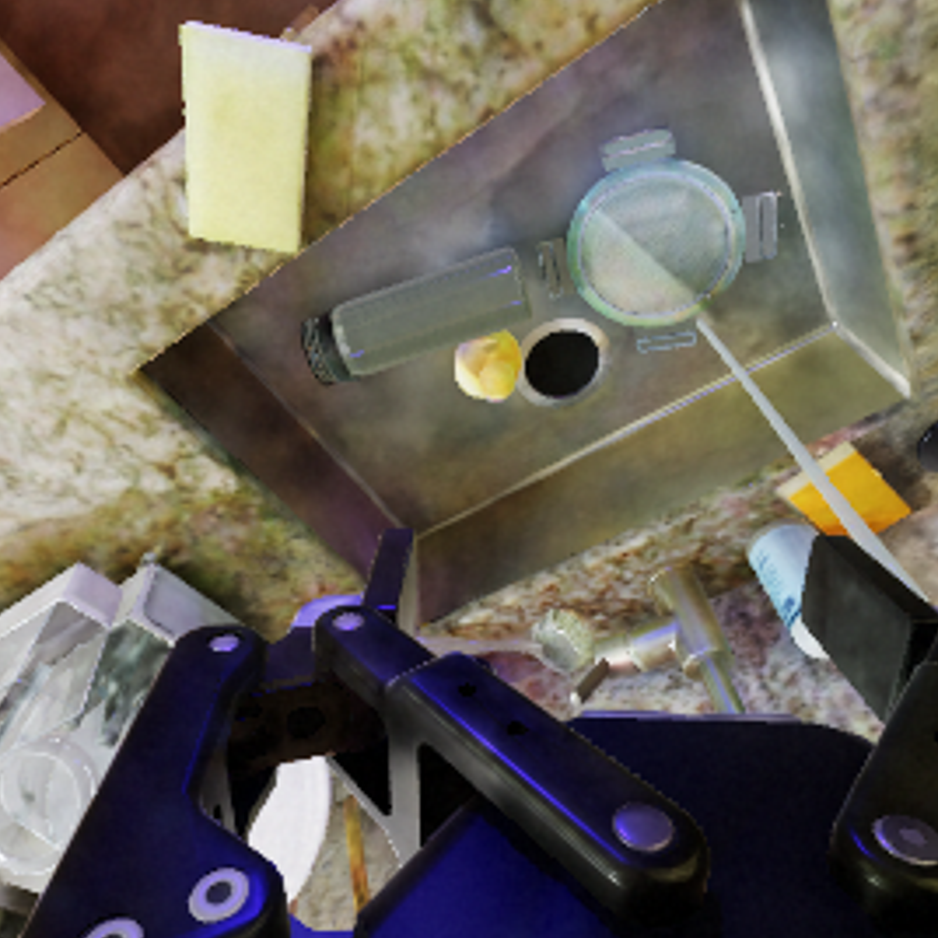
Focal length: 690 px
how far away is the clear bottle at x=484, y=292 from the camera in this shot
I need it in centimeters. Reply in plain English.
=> The clear bottle at x=484, y=292 is at a depth of 59.5 cm.
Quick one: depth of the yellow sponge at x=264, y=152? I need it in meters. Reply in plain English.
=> The distance between the lens and the yellow sponge at x=264, y=152 is 0.409 m.
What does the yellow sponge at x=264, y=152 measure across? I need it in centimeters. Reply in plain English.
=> The physical width of the yellow sponge at x=264, y=152 comes out to 7.1 cm.
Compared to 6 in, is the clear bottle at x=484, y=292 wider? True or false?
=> False
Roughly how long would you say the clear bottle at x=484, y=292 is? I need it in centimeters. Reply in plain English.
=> The maximum extent of the clear bottle at x=484, y=292 is roughly 20.5 cm.
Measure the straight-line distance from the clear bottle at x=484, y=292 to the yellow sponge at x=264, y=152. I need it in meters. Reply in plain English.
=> From the clear bottle at x=484, y=292 to the yellow sponge at x=264, y=152 it is 0.235 m.
